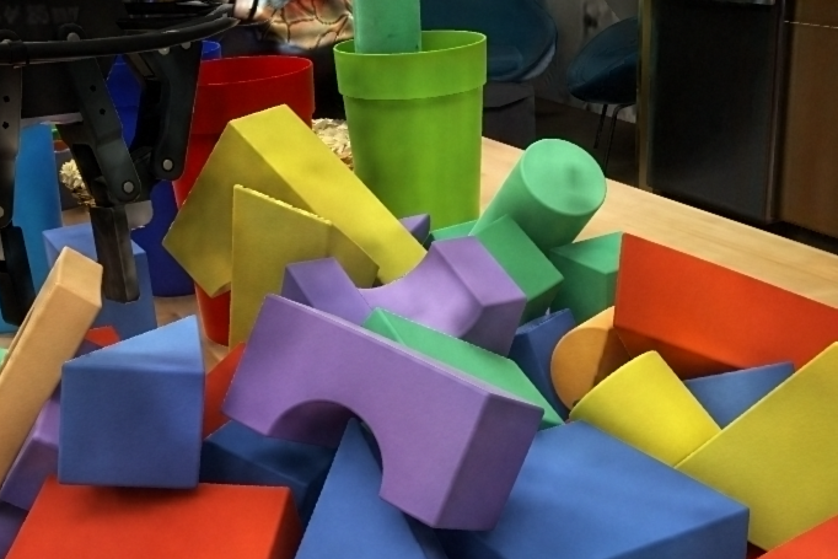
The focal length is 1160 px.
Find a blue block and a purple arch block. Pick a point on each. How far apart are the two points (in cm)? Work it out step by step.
Blue block: at (106, 413), depth: about 31.0 cm
Purple arch block: at (417, 415), depth: about 29.3 cm
Offset in the image plane: about 8.2 cm
Depth offset = 31.0 - 29.3 = 1.7 cm
Straight-line distance = sqrt(offset in the image plane^2 + depth offset^2) = sqrt(8.2^2 + 1.7^2) = 8.4 cm
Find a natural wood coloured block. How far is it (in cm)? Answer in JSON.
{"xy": [0, 445], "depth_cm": 34.9}
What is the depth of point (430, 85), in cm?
63.3
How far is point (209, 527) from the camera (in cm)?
31.4
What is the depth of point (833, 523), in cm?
30.2
